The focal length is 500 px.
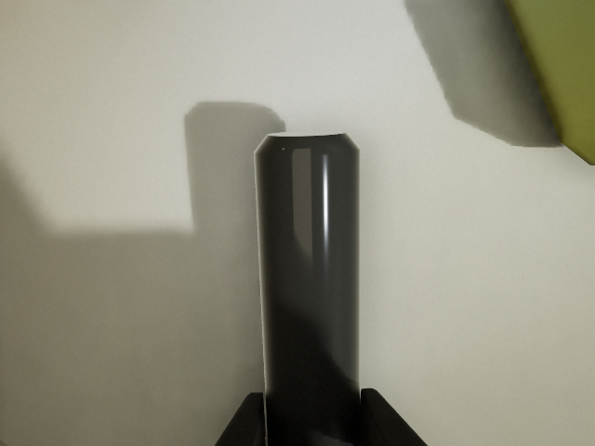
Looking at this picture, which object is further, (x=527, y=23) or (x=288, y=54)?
(x=288, y=54)

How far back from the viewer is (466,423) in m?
0.131

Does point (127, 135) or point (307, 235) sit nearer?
point (307, 235)

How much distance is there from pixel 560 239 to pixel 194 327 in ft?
0.298

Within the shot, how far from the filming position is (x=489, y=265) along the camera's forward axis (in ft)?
0.400

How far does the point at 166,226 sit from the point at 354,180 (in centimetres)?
5.2

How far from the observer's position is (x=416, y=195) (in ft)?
0.387

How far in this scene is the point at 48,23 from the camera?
0.109 meters

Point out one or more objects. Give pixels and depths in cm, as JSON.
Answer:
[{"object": "black marker pen", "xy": [319, 268], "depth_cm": 8.7}]

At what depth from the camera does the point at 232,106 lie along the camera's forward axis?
0.371 ft

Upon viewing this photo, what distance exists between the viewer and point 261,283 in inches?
3.70

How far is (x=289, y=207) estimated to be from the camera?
8.5cm

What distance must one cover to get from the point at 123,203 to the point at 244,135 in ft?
0.107

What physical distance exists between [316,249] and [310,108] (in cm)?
4.1

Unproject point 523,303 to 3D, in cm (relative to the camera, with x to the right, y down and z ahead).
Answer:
(5.6, 2.0, 12.4)

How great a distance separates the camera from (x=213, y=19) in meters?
0.109

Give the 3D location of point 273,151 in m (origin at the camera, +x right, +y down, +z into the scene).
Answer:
(-0.004, -0.012, 0.084)
